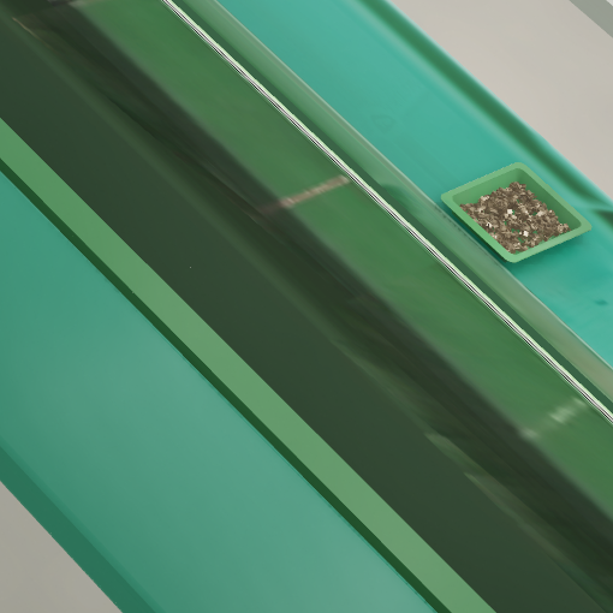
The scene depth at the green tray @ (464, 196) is 11.5 feet.
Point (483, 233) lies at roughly 11.3 feet from the camera.
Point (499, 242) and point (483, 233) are 0.1 feet apart.
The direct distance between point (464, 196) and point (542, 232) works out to 0.4 feet.
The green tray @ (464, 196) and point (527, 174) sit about 0.4 feet from each other.
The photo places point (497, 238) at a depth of 11.4 feet.
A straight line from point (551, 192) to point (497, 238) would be 0.5 feet long.
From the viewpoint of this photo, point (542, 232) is 11.6 feet away.
